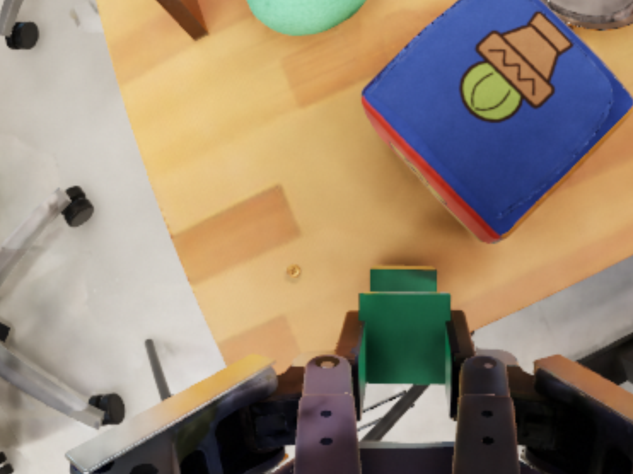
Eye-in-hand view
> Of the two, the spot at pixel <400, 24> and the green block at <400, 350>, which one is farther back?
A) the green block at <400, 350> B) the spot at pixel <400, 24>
B
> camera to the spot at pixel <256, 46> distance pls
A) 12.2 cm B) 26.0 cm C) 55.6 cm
B
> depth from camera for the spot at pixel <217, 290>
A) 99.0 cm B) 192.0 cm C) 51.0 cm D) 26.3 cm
D
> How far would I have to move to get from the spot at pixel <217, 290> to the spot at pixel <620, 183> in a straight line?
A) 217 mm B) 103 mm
A
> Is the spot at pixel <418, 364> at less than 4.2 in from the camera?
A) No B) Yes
A
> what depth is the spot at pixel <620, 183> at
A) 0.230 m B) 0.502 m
A
